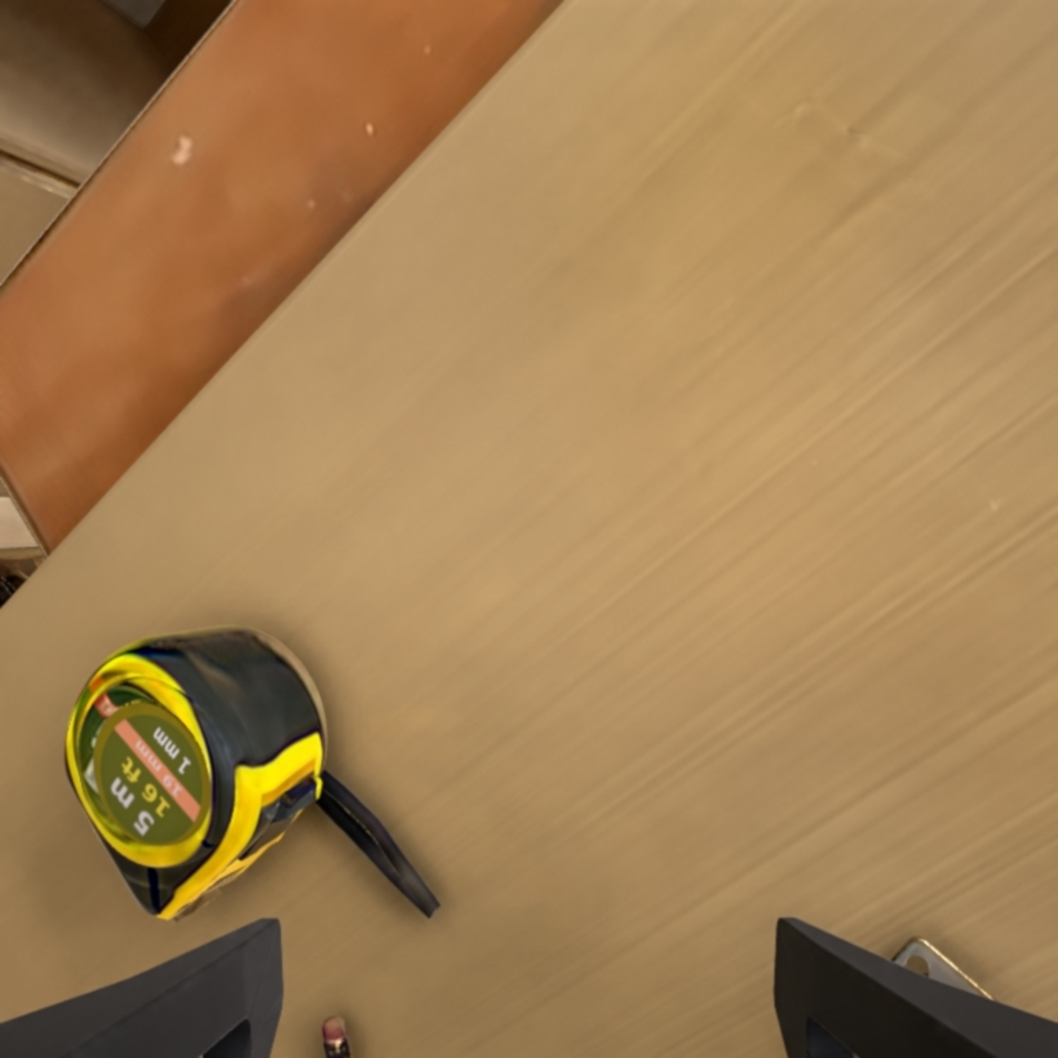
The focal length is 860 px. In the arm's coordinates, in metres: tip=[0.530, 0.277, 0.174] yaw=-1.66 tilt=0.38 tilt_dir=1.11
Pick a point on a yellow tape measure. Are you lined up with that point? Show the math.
Yellow tape measure: at (205, 717)
Where the gripper would land: (660, 776)
Error right in the image ≈ -0.109 m
Error up in the image ≈ 0.015 m
Image right, in the arm's axes = (cos(yaw), sin(yaw)) = (cos(-1.66), sin(-1.66)) = (-0.089, -0.996)
Image up, in the arm's axes = (-sin(yaw), cos(yaw)) = (0.996, -0.089)
Move = error right × image right + error up × image up = -0.109 × (-0.089, -0.996) + 0.015 × (0.996, -0.089) = (0.025, 0.107) m
New position = tip + move = (0.530, 0.277) + (0.025, 0.107) = (0.555, 0.384) m
Distance to move = √(0.025² + 0.107²) = 0.110 m
Lined up (within 0.02 m)? 0.110 ≥ 0.02, so no
